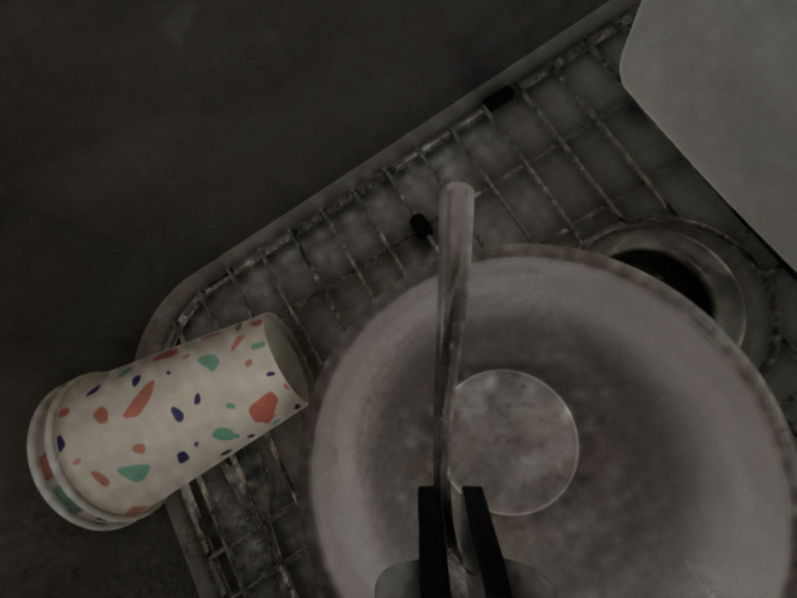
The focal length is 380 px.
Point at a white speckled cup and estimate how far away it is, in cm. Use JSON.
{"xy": [119, 445], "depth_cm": 18.5}
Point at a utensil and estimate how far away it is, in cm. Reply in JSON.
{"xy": [449, 243], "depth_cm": 11.9}
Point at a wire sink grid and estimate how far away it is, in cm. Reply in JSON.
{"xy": [417, 225], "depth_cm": 25.8}
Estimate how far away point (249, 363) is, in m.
0.195
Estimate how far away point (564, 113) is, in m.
0.278
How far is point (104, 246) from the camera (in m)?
0.223
